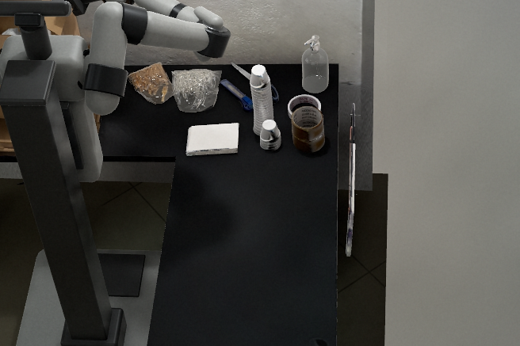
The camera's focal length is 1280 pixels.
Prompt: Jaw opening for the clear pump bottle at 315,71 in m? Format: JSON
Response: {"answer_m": 0.07}

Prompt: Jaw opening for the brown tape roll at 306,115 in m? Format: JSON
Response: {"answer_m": 0.08}

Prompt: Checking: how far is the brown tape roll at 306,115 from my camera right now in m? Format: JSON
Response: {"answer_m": 3.45}

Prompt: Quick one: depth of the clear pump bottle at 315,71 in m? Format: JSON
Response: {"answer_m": 3.52}

